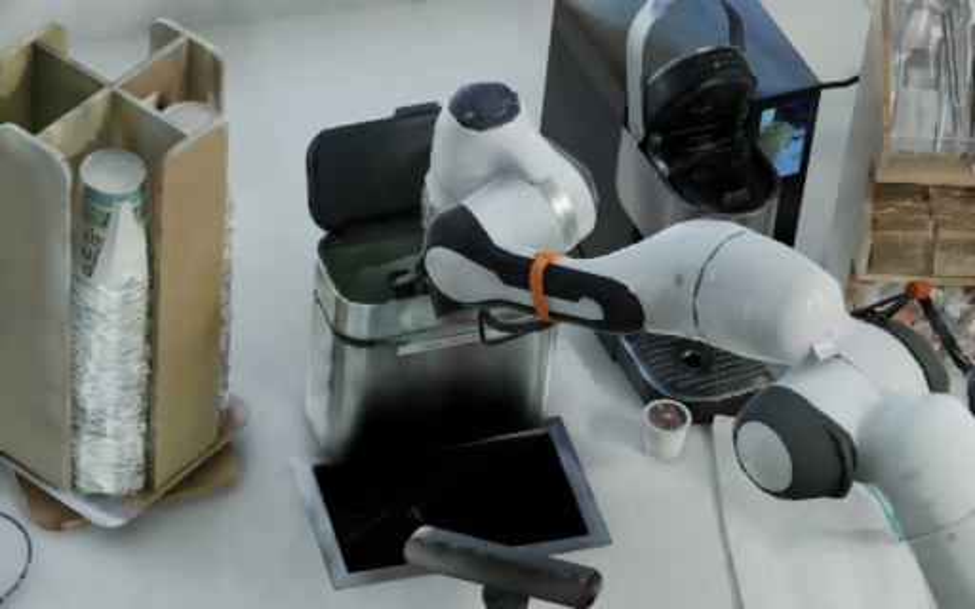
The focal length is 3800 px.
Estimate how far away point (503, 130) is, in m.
3.565
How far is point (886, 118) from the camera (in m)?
3.801
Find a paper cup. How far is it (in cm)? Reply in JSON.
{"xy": [107, 179], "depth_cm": 350.5}
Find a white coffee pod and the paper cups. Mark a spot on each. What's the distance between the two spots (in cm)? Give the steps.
White coffee pod: pixel (667, 438), depth ≈ 386.5 cm
Paper cups: pixel (96, 328), depth ≈ 358.0 cm
Gap across the image ≈ 56.4 cm
Depth gap = 386.5 - 358.0 = 28.5 cm
Straight-line distance = √(gap across the image² + depth gap²) = √(56.4² + 28.5²) = 63.2 cm
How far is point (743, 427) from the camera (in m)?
3.337
